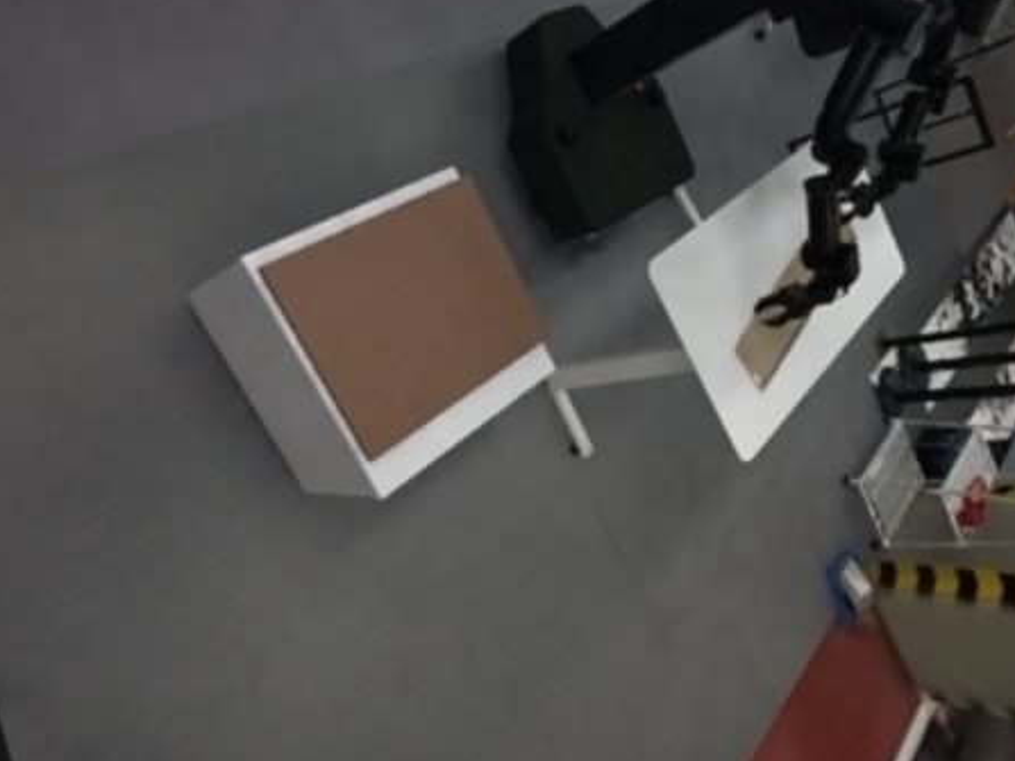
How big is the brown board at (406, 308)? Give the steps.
Physical size ≈ 46.7 cm
Endpoints: (363, 222), (454, 404)
Apparent size = sqrt((454 - 363)^2 + (404 - 222)^2) = 203 px
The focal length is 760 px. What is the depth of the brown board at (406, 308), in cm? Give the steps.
Distance from the camera = focal length * physical size / apparent size = 760 * 46.7 / 203 = 174.8 cm
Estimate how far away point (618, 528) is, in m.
2.711
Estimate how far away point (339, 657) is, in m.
2.000
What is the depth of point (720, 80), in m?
3.539
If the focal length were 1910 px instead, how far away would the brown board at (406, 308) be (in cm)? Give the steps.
Distance from the camera = focal length * physical size / apparent size = 1910 * 46.7 / 203 = 439.4 cm
